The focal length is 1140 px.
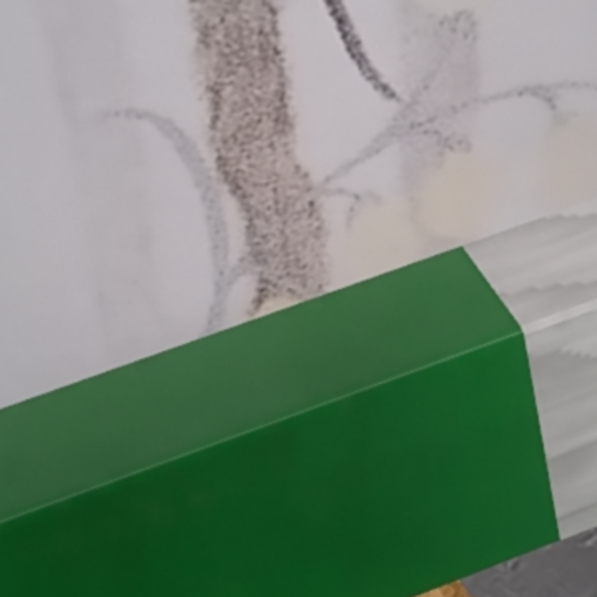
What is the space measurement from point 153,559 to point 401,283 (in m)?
0.017

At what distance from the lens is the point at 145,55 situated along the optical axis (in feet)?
1.330

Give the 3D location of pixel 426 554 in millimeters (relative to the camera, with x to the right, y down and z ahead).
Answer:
(6, 12, 56)

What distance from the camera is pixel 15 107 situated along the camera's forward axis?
1.316 ft

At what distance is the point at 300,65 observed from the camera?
0.423 metres

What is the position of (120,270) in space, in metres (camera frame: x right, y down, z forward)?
(-0.068, -0.011, 0.440)

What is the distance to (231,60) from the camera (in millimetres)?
415

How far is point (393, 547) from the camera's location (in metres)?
0.055

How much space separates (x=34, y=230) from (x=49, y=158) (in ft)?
0.093

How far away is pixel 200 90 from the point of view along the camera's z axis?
417 mm

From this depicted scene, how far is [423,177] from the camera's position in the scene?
459 millimetres

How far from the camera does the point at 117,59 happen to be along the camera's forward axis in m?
0.403

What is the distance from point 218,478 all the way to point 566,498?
0.018 m

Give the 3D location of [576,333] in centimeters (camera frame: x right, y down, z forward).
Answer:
(1.2, 0.2, 5.0)

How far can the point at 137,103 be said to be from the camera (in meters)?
0.413
